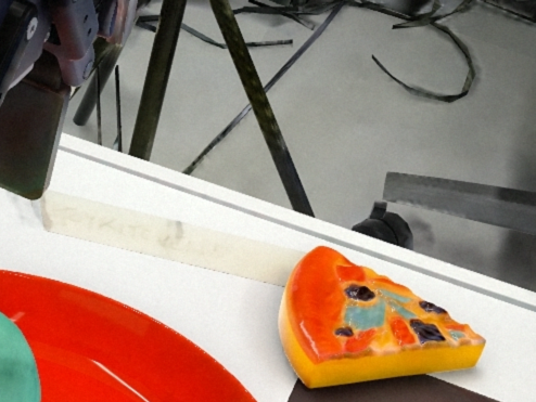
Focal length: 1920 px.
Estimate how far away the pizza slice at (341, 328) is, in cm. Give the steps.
True size ≈ 5.7 cm
Endpoints: (282, 298), (429, 373)
Size in the image = √((429 − 282)² + (373 − 298)²) = 165 px
Depth = focal length × true size / size in the image = 1920 × 5.7 / 165 = 66.3 cm
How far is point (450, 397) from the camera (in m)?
0.65
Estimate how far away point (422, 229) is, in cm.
220.0
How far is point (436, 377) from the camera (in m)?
0.66
